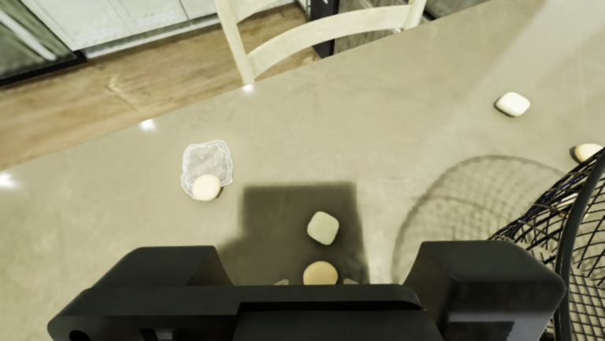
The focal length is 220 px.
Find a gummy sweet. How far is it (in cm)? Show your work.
Pixel: (208, 188)
Edge pixels: (193, 187), (220, 187)
Apparent size = 220 - 193 = 27 px
Real size ~ 2.2 cm
Distance from the camera = focal length * real size / apparent size = 220 * 2.2 / 27 = 17.9 cm
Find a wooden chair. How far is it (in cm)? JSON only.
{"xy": [321, 34], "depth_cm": 48.5}
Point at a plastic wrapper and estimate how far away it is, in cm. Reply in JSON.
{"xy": [205, 161], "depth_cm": 20.4}
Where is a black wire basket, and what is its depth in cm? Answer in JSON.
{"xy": [563, 334], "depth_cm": 5.8}
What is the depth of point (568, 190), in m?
0.085
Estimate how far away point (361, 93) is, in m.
0.249
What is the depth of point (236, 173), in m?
0.206
